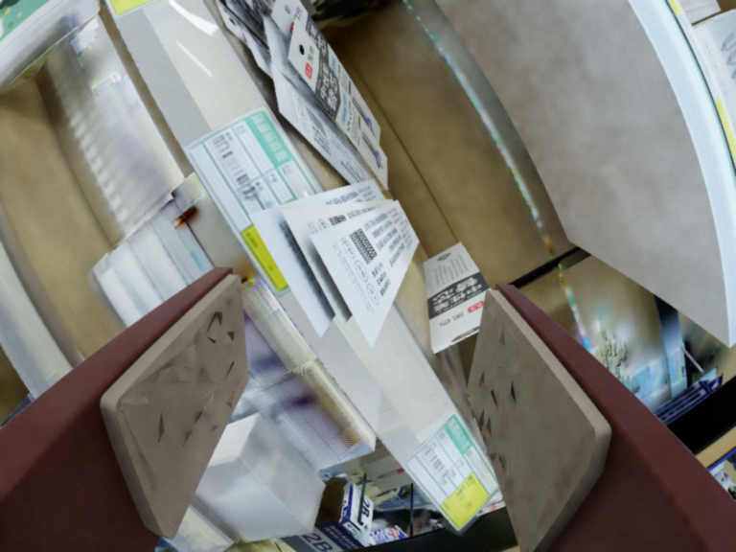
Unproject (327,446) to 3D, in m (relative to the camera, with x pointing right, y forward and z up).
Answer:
(-0.035, 0.301, -0.146)

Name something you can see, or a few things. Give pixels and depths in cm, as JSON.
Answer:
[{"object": "white box", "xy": [276, 476], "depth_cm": 25.7}]

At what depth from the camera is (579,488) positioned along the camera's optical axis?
0.029 m

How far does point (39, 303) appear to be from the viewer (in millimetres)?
210

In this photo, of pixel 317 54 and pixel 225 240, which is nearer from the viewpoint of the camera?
pixel 317 54

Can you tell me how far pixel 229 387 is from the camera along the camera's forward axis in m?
0.058

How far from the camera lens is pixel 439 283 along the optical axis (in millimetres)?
290

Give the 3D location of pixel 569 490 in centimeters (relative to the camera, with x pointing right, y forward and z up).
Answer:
(2.0, 3.0, -2.1)

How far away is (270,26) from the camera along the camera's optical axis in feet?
0.535

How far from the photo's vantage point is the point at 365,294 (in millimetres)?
118

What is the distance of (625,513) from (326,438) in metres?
0.304

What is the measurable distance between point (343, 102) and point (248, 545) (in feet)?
2.102

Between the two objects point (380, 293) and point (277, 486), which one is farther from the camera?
point (277, 486)

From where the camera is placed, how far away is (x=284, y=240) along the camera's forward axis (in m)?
0.098

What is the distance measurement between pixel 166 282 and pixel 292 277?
0.722ft

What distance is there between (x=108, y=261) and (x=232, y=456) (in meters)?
0.190

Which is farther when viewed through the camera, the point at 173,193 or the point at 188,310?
the point at 173,193

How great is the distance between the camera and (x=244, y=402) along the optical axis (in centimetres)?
29.4
